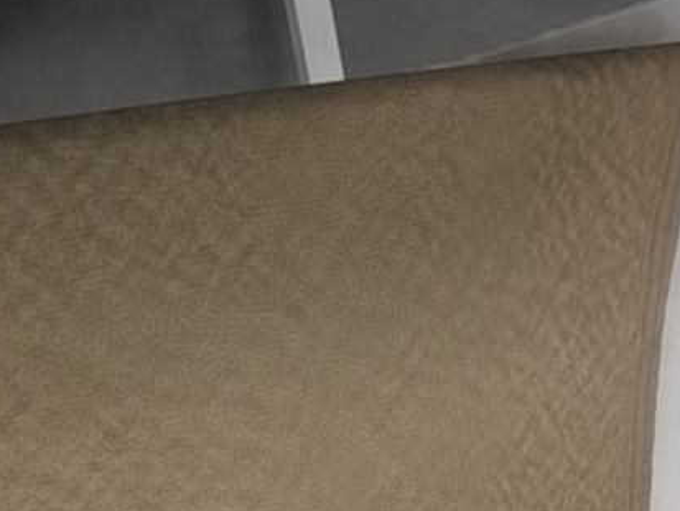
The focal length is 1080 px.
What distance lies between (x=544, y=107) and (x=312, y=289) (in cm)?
9.7

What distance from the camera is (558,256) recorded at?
390 millimetres

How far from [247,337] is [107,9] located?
845mm

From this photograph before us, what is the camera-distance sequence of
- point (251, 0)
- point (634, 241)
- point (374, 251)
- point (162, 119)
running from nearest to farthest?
point (162, 119) < point (374, 251) < point (634, 241) < point (251, 0)

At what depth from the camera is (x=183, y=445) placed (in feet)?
1.06

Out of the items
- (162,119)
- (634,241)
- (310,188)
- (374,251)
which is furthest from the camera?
(634,241)

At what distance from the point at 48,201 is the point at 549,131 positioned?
171mm

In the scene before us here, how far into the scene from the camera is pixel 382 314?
13.85 inches

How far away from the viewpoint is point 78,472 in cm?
30.7

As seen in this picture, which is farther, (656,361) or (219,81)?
(219,81)

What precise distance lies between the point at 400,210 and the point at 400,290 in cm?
2.8

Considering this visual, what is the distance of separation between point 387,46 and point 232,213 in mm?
1021

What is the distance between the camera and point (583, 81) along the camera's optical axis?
1.195ft

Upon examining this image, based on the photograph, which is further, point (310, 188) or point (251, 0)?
point (251, 0)

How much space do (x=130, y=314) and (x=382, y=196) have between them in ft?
0.29

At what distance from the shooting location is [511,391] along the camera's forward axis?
395 millimetres

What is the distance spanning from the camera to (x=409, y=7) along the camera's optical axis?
1301mm

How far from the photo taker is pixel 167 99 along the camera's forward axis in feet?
3.80

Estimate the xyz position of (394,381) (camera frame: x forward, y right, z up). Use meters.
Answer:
(0.362, 0.018, -0.042)

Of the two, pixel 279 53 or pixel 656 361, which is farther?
pixel 279 53

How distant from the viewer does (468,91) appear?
340 mm

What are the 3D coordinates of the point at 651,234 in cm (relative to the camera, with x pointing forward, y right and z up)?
(41.2, 11.4, 0.7)

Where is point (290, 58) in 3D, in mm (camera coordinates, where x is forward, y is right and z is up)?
(1229, -56, 222)
